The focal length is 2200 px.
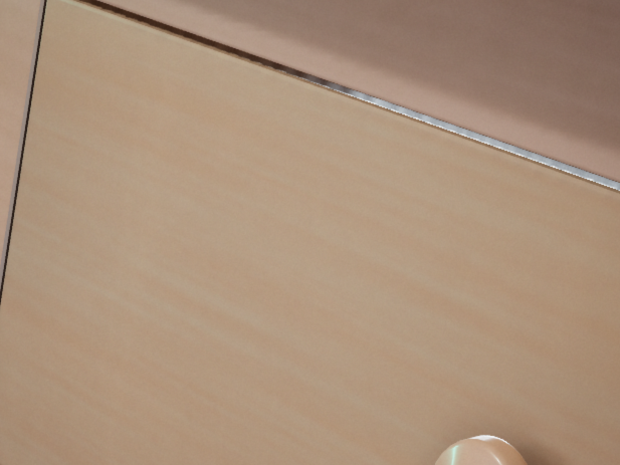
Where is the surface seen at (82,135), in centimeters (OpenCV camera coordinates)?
(-7.8, -3.3, 75.2)

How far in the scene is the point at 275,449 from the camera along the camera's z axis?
2.191 ft

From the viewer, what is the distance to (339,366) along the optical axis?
0.645 meters

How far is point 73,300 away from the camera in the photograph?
755mm

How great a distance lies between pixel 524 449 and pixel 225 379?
13.2cm

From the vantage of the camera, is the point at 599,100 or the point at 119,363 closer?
the point at 599,100

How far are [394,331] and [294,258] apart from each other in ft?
0.163

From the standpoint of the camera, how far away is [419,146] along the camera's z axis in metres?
0.619

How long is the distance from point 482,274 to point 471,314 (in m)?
0.012

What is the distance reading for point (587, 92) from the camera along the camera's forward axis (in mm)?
569

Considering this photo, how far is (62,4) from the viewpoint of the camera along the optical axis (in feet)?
2.501

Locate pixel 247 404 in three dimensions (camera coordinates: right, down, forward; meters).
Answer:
(-0.019, 0.053, 0.679)

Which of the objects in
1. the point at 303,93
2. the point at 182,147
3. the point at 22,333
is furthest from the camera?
the point at 22,333

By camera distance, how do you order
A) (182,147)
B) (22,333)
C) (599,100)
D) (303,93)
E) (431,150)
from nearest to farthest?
(599,100) < (431,150) < (303,93) < (182,147) < (22,333)

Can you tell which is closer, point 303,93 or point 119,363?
point 303,93

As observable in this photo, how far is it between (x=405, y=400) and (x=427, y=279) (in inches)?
1.39

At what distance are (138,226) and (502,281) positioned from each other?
0.566 ft

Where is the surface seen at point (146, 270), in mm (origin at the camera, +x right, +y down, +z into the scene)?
(-54, 13, 722)

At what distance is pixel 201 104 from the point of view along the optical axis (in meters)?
0.699

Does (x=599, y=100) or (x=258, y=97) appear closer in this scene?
(x=599, y=100)

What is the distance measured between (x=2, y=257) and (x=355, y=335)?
0.646ft

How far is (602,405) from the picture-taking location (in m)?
0.564

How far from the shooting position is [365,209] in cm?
63.7
